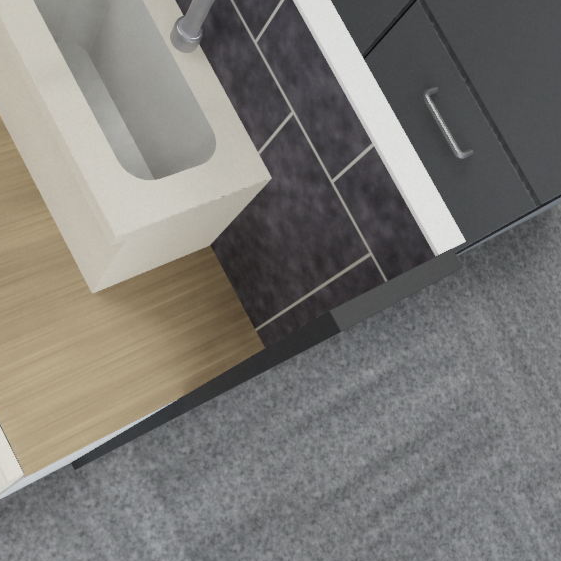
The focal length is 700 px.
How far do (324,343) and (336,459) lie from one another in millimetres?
192

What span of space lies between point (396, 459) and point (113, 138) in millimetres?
805

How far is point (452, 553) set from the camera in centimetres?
114.7

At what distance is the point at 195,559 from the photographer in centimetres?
95.2

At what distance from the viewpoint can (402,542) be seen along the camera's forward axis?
1.112 meters

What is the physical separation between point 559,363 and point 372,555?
0.568m

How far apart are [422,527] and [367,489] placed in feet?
0.381

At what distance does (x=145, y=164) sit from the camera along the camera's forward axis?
0.549m

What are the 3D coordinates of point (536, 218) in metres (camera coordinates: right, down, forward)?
(0.514, -0.121, 1.505)

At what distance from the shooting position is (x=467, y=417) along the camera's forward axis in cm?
125.5

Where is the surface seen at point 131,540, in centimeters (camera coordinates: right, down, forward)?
(-20.6, 36.0, 92.0)

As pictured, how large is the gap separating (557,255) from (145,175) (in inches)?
45.59

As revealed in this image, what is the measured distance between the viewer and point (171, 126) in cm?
50.5

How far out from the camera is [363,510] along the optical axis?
1.100 m

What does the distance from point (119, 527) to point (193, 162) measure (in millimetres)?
618

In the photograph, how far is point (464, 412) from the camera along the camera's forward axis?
1256mm

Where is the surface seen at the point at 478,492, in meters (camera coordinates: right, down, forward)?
(0.337, 0.365, 1.211)

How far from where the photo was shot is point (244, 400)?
1.072 metres
